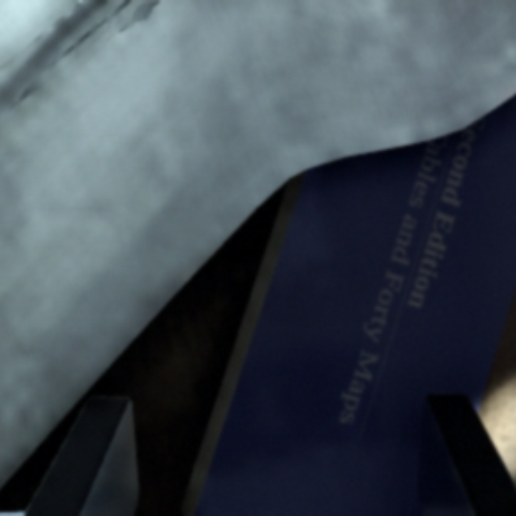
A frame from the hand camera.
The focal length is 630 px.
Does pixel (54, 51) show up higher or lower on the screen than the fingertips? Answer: Pixel (54, 51) is higher in the photo.
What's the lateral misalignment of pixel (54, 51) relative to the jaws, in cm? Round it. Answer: Close to 4cm to the left.
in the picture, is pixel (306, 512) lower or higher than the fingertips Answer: In the picture, pixel (306, 512) appears lower than the fingertips.
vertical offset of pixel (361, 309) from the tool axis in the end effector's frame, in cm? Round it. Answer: Move the gripper 2cm up.
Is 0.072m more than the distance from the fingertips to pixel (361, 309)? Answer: yes
